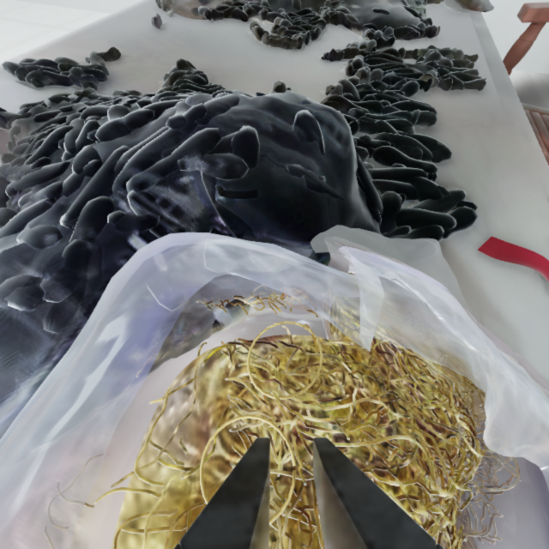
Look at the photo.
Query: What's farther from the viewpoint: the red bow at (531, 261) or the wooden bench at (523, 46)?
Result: the wooden bench
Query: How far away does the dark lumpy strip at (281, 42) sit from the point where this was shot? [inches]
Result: 15.3 inches
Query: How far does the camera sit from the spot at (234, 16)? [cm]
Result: 46.2 centimetres
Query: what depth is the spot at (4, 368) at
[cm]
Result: 10.2 centimetres
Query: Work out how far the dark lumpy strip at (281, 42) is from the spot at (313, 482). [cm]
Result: 57.7 centimetres
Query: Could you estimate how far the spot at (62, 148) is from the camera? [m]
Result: 0.169 metres
